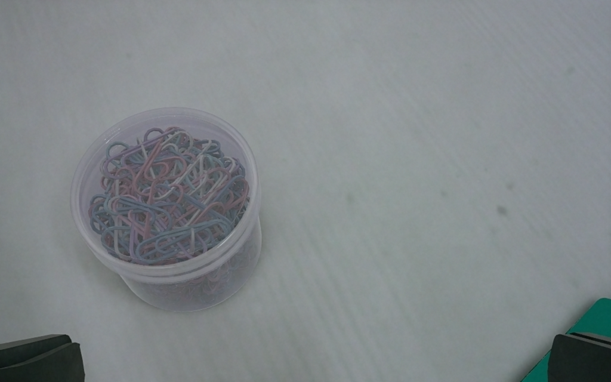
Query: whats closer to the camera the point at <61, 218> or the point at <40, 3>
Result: The point at <61, 218>
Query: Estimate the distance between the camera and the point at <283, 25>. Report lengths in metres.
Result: 0.280 m
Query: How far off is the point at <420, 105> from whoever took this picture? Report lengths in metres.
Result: 0.258 m
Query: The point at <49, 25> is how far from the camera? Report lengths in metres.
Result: 0.283 m
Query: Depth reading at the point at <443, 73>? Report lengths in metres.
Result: 0.266 m
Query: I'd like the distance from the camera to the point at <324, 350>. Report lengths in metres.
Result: 0.212 m
